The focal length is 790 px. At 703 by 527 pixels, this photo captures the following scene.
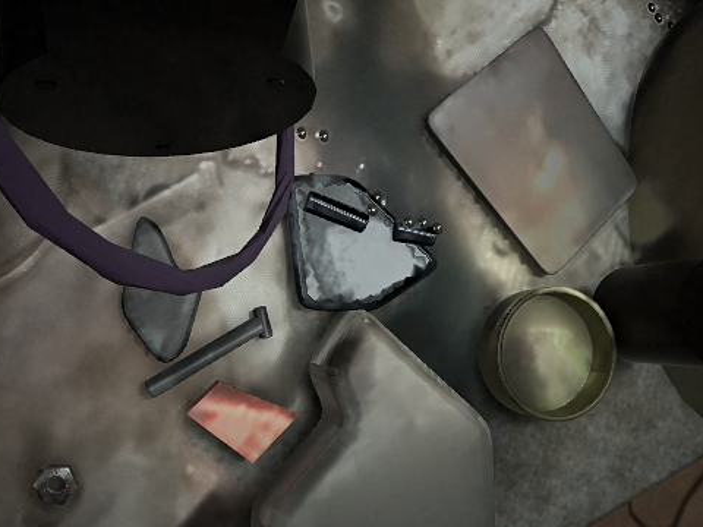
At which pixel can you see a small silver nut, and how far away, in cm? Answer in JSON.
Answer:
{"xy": [49, 498], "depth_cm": 30.9}

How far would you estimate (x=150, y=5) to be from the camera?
0.110 m

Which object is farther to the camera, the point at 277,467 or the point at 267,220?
the point at 277,467

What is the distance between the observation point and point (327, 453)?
0.305 meters

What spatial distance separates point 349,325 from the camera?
0.314 metres

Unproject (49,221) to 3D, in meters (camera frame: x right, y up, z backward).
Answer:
(-0.049, 0.007, -0.127)

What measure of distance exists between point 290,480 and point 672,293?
174 millimetres

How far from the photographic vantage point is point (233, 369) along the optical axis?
33.9 cm

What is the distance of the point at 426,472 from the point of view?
31.2 centimetres

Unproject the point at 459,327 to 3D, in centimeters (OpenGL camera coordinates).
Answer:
(5.0, -3.0, -36.9)

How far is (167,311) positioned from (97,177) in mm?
63

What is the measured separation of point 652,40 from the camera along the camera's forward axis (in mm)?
411

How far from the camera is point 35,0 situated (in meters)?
0.122

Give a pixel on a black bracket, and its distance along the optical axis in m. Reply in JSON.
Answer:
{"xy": [327, 212], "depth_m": 0.340}

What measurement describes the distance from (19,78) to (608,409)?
33.2 cm

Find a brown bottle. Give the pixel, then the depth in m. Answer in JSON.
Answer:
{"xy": [683, 316], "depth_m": 0.319}

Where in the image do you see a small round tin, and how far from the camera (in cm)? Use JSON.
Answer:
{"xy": [558, 379], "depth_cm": 37.4}

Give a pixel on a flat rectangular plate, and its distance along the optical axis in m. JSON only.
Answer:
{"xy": [557, 201], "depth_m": 0.379}

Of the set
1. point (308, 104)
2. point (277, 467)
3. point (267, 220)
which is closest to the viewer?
point (308, 104)

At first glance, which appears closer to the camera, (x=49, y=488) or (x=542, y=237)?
(x=49, y=488)

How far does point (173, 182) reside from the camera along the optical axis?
1.110 feet

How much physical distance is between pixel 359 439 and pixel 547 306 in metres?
0.123
